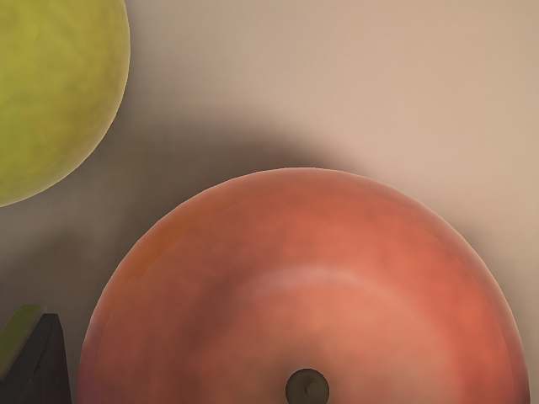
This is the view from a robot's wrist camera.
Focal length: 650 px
(1) If the jaws kept going straight ahead, would they pass within 1 centimetre of pixel (227, 123)?
Solution: no
(2) Distance and direction, both horizontal and vertical, from the gripper's aim to pixel (92, 90) in centimeters? Say it as you would aloud.
Solution: left by four centimetres, up by four centimetres
(3) For the gripper to line up with pixel (336, 135), what vertical move in the end effector's frame is needed in centimeters? Say it as you would aloud.
Solution: up by two centimetres
(4) How far is pixel (227, 123) in front of your fingers, counting only the gripper's forward direction in centimeters? Say it as you would aloud.
Solution: six centimetres
(5) Along the line the hand is pointing, how far ahead of the fingertips does pixel (336, 135) lie in centimeters? Say it as you would aloud.
Solution: six centimetres
